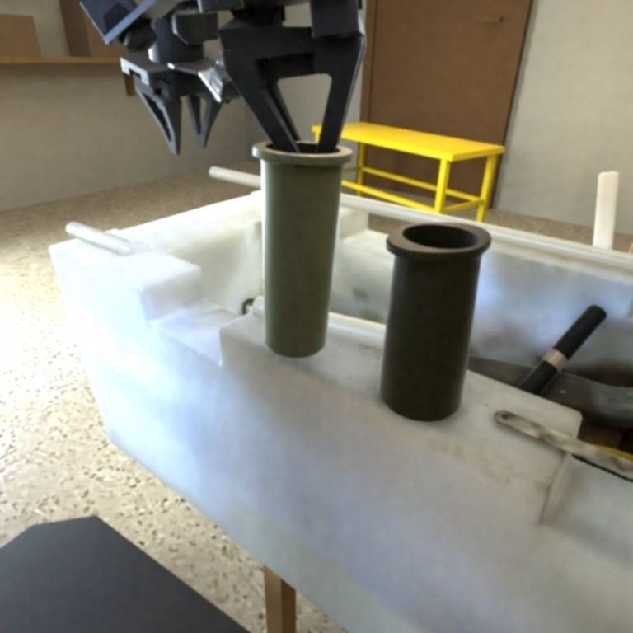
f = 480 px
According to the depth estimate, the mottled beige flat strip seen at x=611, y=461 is 9 inches from the camera.
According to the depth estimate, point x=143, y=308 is 17 inches from the camera.
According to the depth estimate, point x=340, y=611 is 16 inches from the camera.
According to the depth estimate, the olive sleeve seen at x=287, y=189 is 10 inches from the camera.
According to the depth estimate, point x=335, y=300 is 27 inches from the camera.
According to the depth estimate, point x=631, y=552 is 9 inches from the camera.
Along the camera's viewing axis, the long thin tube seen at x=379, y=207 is 24 inches out.
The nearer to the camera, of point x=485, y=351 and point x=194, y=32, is point x=194, y=32.
